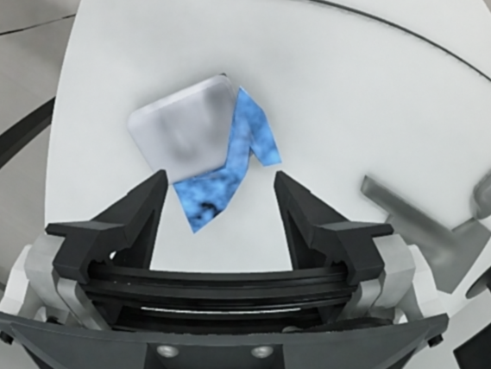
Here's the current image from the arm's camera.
Q: In the gripper's own coordinates, how far up or down is the desk cable seen at x=402, y=28 from its approach axis?
A: up 9.6 cm
Q: In the gripper's own coordinates, how far up or down is the surface at x=174, y=68 from its approach axis?
A: up 4.6 cm
Q: In the gripper's own coordinates, how far up or down is the surface at x=456, y=230 from its approach axis?
A: down 18.4 cm
Q: Would you say the desk cable seen at x=402, y=28 is left or right of the gripper?
A: right
Q: How far in front of the tool tip does the desk cable seen at x=402, y=28 sit along the approach axis, ignoring sideways offset?
A: 9.7 cm
Q: What is the Euclidean distance from the gripper fingertips to the case?
A: 6.4 cm
Q: fingertips to the surface at x=174, y=68, forward component along the gripper's pointing direction only?
A: 9.7 cm
Q: From the wrist camera, does the surface at x=174, y=68 show up left or right of the gripper?
A: left
